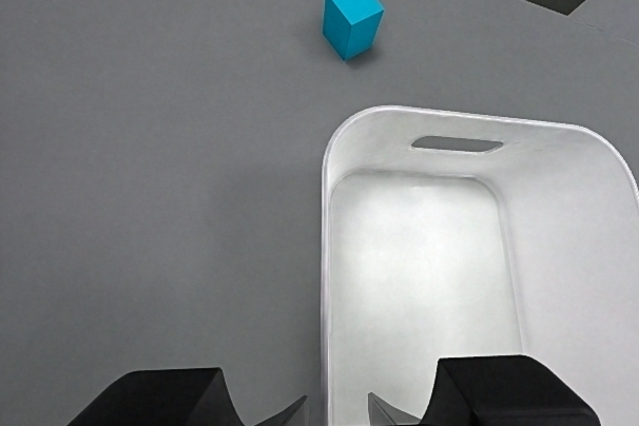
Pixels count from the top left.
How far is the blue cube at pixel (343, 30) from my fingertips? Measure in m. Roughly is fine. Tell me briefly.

approx 0.29 meters

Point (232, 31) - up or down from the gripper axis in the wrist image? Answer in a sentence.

Shift up.

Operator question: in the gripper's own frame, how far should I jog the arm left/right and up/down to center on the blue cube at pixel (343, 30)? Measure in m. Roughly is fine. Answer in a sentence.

To line the gripper up with the blue cube at pixel (343, 30) in its own frame, it should move 0.01 meters to the right and 0.26 meters up.

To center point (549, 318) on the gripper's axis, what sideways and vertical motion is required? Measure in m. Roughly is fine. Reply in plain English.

0.18 meters to the right and 0.01 meters up, then it's aligned.

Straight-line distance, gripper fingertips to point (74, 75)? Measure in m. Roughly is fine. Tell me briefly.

Roughly 0.32 meters.

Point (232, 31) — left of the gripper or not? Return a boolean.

True

